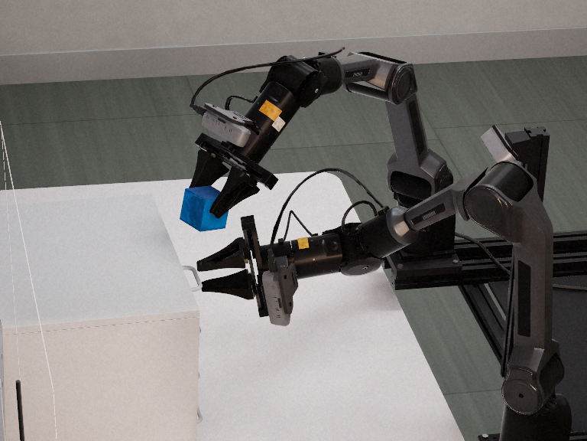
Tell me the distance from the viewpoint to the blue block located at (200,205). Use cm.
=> 312
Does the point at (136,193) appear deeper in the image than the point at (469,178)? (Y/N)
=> Y
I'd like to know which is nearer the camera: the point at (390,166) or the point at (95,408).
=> point at (95,408)
